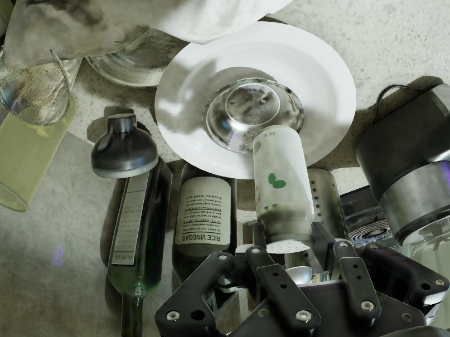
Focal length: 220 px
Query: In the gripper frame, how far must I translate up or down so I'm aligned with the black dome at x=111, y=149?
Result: 6.7 cm up
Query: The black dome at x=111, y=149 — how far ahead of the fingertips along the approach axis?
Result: 7.7 cm
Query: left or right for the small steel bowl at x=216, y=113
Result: Left
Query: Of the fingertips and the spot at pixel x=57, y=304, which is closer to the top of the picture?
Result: The fingertips
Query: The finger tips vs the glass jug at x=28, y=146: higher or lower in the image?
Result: Lower
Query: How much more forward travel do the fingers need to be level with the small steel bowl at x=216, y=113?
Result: 12.2 cm
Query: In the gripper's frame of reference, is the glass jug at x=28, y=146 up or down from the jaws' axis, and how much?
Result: 8.5 cm up
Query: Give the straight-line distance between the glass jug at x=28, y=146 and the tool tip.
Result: 27.1 cm
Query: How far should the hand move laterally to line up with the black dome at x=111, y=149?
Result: 18.6 cm to the left
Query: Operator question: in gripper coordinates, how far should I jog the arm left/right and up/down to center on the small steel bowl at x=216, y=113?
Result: 6.5 cm to the left and 10.0 cm up
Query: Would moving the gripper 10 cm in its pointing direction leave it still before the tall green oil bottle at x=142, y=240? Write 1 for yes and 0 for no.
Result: 0
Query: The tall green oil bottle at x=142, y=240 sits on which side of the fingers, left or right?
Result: Left
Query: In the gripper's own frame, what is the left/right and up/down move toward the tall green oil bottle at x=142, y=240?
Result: 16.5 cm to the left and 5.2 cm down
